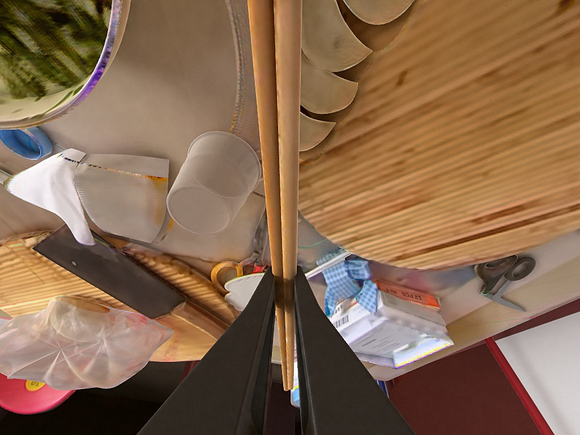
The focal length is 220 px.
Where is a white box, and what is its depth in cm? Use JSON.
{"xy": [413, 308], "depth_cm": 32.3}
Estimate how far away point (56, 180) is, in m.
0.190
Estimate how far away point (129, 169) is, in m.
0.202
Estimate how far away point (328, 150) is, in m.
0.193
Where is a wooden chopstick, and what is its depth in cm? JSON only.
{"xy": [263, 95], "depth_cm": 6.0}
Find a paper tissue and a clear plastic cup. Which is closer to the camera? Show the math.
Paper tissue: pixel (138, 193), depth ≈ 22.0 cm
Clear plastic cup: pixel (209, 182), depth ≈ 15.8 cm
Depths: 15.8 < 22.0
Closer: clear plastic cup
